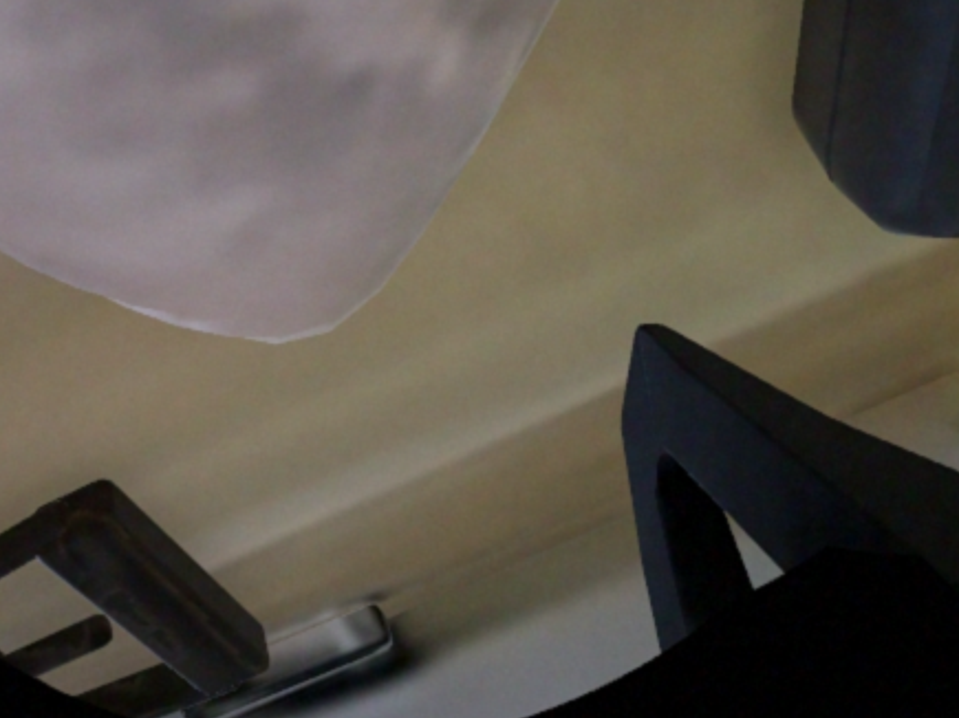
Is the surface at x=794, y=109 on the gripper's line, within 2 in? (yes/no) no
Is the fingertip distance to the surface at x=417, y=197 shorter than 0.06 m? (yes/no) yes
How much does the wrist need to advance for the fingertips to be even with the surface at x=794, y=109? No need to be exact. 8 cm
